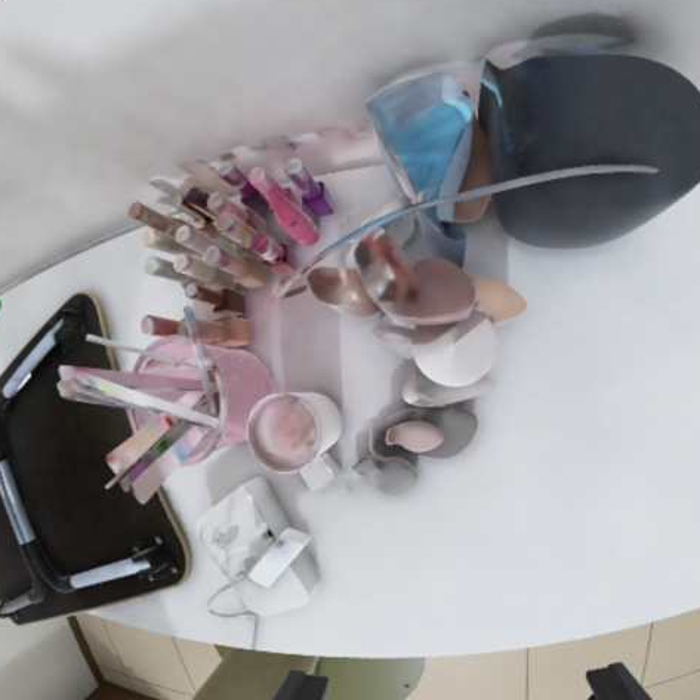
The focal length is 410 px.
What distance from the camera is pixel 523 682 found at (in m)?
0.945

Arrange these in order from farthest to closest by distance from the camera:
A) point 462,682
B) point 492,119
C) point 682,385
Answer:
1. point 462,682
2. point 682,385
3. point 492,119

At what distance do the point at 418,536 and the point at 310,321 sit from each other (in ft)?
0.660

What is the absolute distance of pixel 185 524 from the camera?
0.366 metres

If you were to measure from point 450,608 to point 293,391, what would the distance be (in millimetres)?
236

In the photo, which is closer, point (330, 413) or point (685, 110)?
point (685, 110)

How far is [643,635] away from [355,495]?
53.23 inches

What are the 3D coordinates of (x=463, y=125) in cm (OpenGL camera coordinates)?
(5.7, 12.7, -19.9)

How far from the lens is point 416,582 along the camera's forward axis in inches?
12.21

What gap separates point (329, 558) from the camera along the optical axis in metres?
0.329

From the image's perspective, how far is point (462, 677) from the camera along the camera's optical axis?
998 millimetres

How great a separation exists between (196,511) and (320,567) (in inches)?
5.29

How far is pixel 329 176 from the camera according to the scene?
13.75 inches

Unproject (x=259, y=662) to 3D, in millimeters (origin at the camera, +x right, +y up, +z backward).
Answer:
(-179, -504, -533)

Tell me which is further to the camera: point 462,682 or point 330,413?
point 462,682

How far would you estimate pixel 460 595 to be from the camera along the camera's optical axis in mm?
300

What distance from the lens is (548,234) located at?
256 mm

